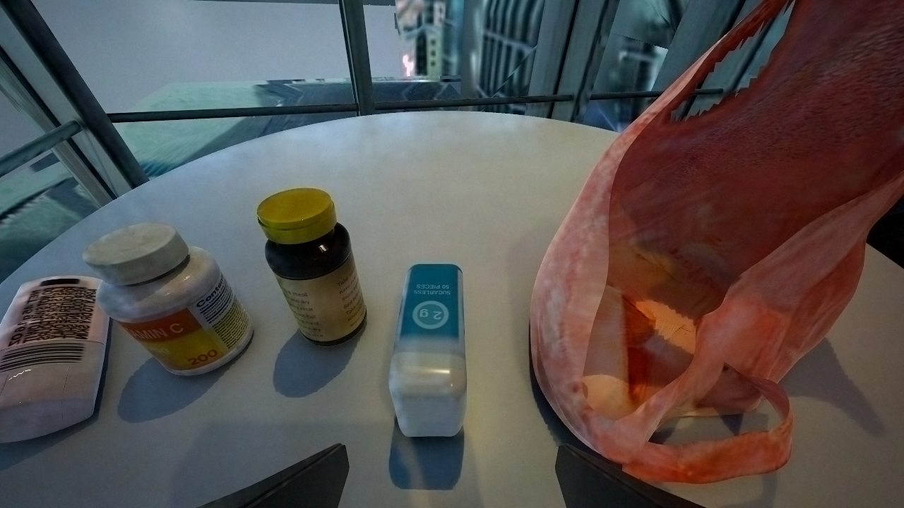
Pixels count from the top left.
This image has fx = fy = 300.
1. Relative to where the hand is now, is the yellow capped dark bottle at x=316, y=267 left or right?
Left, no doubt.
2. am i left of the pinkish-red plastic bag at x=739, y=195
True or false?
true
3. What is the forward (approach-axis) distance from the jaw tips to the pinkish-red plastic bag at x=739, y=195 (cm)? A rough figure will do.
It's 21cm.
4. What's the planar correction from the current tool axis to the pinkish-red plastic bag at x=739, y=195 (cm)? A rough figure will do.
Go 26cm right and 4cm up.
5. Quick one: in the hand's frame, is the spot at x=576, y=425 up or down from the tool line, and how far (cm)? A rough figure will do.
It's 5cm down in the gripper's frame.
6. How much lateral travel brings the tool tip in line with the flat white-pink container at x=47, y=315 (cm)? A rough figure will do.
About 27cm left, I think.
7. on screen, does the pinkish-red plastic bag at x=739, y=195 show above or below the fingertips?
The pinkish-red plastic bag at x=739, y=195 appears above the fingertips in the 2D image.
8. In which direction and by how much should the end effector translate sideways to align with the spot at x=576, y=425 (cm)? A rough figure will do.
Around 7cm right.
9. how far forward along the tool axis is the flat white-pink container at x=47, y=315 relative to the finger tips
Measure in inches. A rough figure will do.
I'd say 4in.
